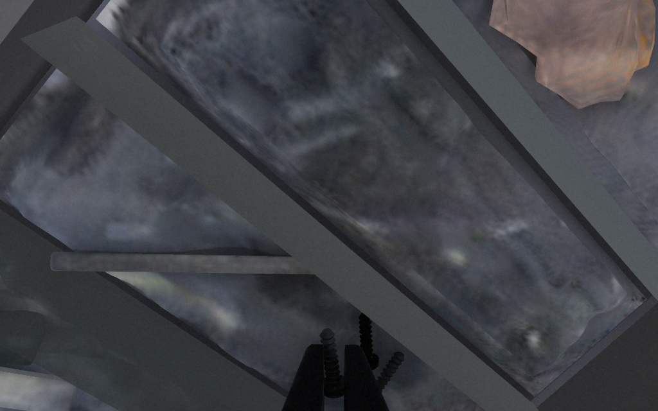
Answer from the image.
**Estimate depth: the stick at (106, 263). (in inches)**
around 4.8in

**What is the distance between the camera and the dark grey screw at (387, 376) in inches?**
around 5.8in

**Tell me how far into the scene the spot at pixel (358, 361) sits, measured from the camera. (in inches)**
around 4.3in

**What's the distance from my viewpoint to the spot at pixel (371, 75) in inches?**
around 4.6in

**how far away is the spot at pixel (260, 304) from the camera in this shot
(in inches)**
around 5.4in

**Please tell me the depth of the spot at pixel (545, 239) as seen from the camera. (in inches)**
around 5.6in

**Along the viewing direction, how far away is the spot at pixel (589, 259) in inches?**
around 5.7in

